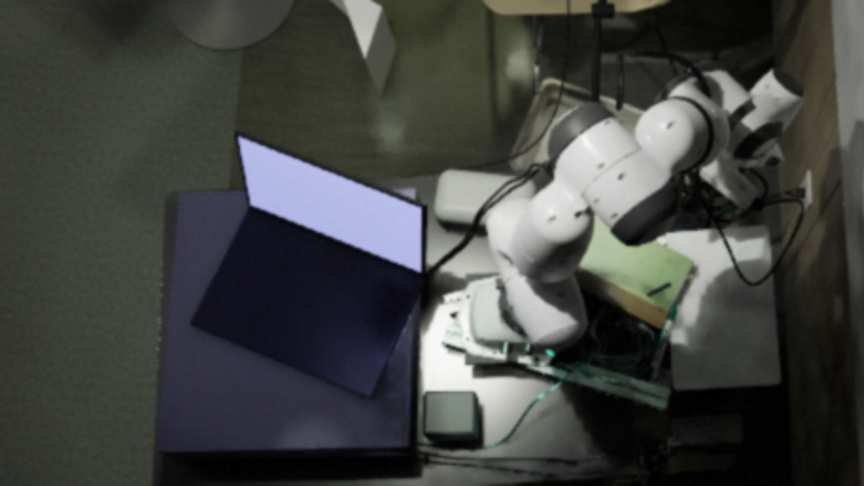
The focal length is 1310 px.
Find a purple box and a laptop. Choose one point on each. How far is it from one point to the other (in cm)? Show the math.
Purple box: pixel (241, 415), depth: about 229.8 cm
Laptop: pixel (324, 261), depth: about 237.7 cm
Gap across the image: about 29.2 cm
Depth gap = 237.7 - 229.8 = 7.9 cm
Straight-line distance = sqrt(gap across the image^2 + depth gap^2) = sqrt(29.2^2 + 7.9^2) = 30.2 cm
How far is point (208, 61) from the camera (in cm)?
368.3
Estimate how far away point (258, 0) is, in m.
3.723
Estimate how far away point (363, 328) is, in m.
2.337
